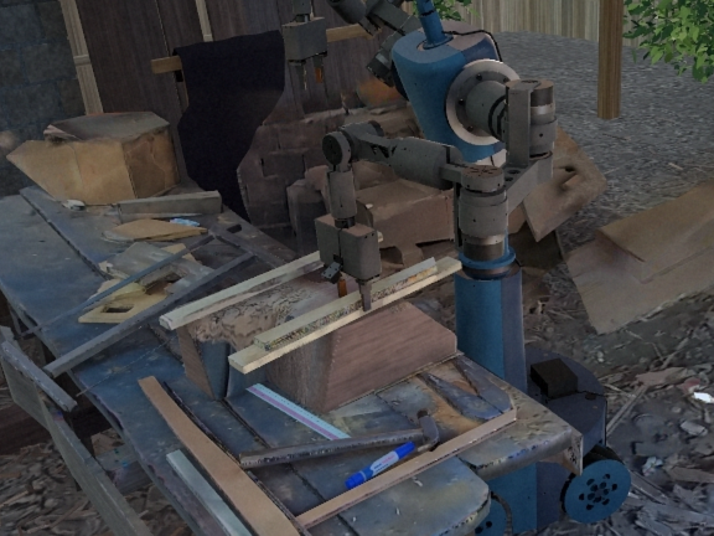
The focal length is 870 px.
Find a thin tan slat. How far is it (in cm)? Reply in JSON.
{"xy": [471, 436], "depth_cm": 152.8}
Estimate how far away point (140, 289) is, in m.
2.058
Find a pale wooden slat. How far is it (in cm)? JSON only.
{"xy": [241, 361], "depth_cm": 147.8}
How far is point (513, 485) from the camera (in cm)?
203.1
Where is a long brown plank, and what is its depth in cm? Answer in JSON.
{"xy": [237, 485], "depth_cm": 142.7}
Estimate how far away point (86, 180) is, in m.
2.681
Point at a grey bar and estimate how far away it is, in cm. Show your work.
Pixel: (73, 356)
Endpoints: (33, 380), (266, 250)
Span in pixels = √((266 - 33)² + (380 - 250)²) = 267 px
Actual span ≈ 58.2 cm
Depth = focal length · actual span / span in pixels = 870 · 58.2 / 267 = 189.6 cm
